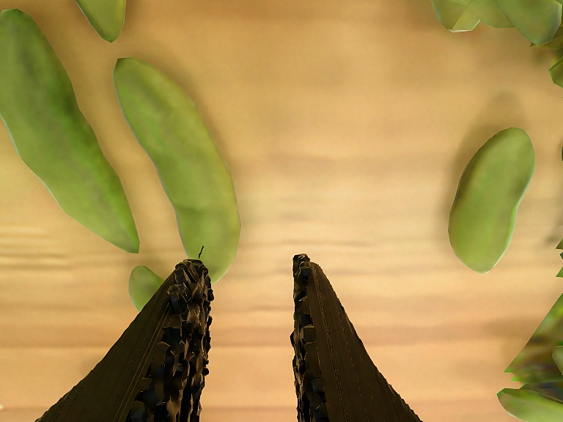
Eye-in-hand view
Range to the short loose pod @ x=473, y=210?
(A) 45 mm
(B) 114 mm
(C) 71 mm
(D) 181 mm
B
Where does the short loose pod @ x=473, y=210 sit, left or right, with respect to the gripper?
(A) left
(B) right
B
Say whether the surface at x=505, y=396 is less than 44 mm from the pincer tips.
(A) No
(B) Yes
A
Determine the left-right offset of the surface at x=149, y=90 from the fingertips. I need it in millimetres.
Left: 16 mm
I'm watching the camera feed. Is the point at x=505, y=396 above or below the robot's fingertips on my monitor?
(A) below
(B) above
A
